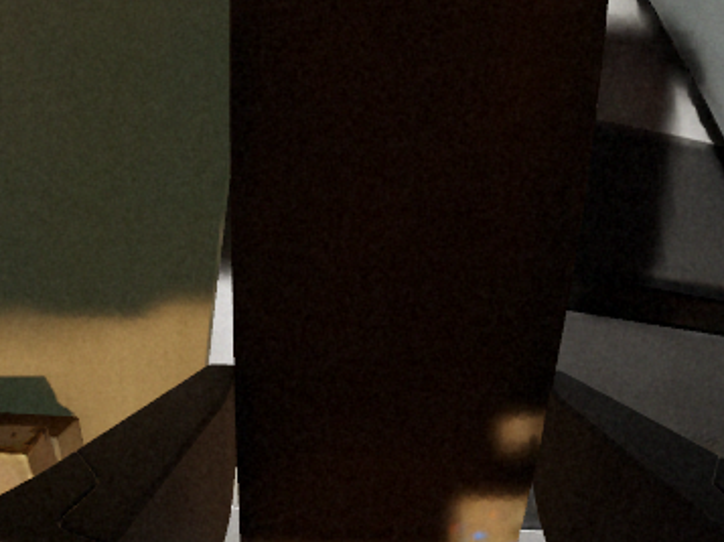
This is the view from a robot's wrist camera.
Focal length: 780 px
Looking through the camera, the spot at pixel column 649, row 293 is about 243 mm away.
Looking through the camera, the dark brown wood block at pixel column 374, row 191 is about 89 mm away.
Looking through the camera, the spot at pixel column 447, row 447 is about 101 mm away.
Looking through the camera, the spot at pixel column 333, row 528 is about 105 mm away.
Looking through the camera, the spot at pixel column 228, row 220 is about 184 mm away.
